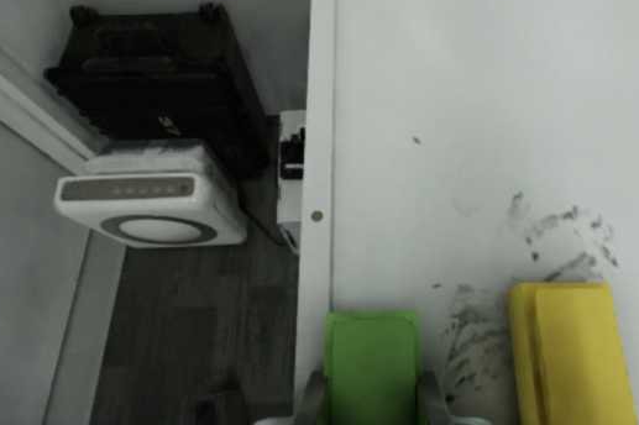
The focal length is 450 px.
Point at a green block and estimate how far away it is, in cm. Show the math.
Position in the image: (373, 342)
Edge pixels: (323, 368), (422, 368)
Apparent size = 422 - 323 = 99 px
Real size ≈ 3.2 cm
Distance = focal length · real size / apparent size = 450 · 3.2 / 99 = 14.5 cm
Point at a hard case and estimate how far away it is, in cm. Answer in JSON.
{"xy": [145, 94], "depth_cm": 128.7}
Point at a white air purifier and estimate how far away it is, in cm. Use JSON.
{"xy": [140, 211], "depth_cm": 122.6}
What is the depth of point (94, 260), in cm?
160.7
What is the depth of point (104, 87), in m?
1.248
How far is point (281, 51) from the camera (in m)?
1.491
